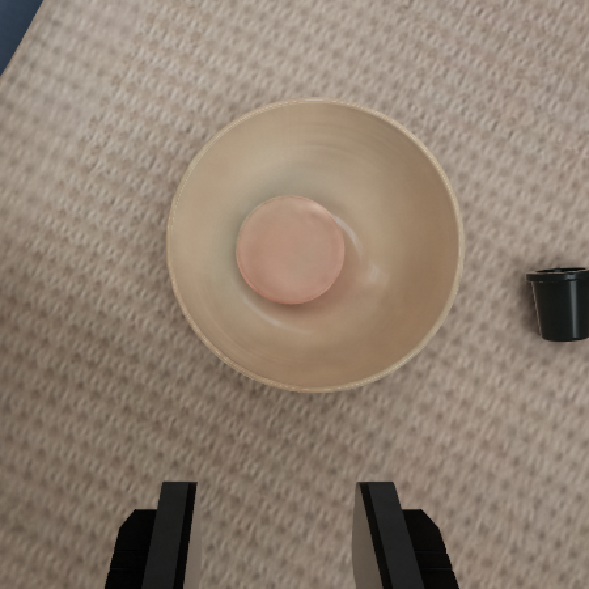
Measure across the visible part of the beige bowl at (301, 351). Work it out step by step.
Real size: about 11.6 cm
Edges: (164, 244), (464, 244)
Size in the image = 464 - 164 = 300 px
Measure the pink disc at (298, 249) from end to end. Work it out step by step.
Real size: about 4.9 cm
Edges: (235, 249), (344, 249)
Size in the image = 344 - 235 = 109 px
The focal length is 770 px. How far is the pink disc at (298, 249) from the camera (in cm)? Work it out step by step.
Depth = focal length * real size / size in the image = 770 * 4.9 / 109 = 34.6 cm
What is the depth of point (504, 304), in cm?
35.3
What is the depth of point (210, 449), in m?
0.348
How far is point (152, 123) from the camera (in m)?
0.364
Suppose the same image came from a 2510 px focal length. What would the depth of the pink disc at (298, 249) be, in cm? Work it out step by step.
Depth = focal length * real size / size in the image = 2510 * 4.9 / 109 = 112.8 cm
